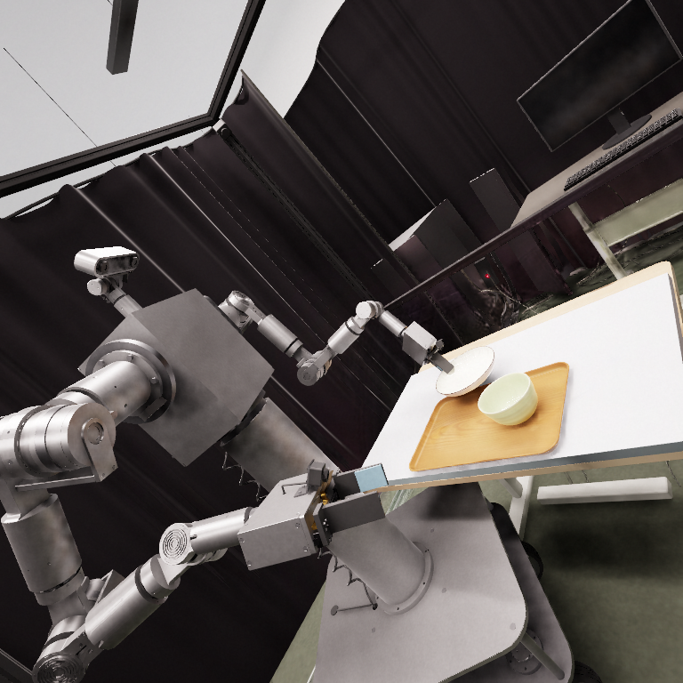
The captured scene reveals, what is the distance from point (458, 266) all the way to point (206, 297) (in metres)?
1.35

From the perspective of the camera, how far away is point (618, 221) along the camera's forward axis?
1.94 metres

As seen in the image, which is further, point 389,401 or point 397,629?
point 389,401

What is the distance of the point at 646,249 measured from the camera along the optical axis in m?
2.24

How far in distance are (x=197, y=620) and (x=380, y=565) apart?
3.881 feet

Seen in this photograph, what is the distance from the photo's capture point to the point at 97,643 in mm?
542

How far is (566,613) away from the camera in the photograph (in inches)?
43.00

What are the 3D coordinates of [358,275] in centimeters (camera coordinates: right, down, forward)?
(11.4, -43.6, 254.6)

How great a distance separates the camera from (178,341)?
780 mm

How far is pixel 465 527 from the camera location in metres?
1.02

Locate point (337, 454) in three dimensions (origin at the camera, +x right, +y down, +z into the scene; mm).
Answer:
(-22, 630, 2151)

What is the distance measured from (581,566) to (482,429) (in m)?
0.67

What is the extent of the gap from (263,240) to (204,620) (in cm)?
195.5

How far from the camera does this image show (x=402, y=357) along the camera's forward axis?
106.73 inches

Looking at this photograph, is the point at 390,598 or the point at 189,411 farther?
the point at 390,598

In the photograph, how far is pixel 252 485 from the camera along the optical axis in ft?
6.41

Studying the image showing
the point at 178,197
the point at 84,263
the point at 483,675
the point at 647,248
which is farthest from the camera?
the point at 647,248
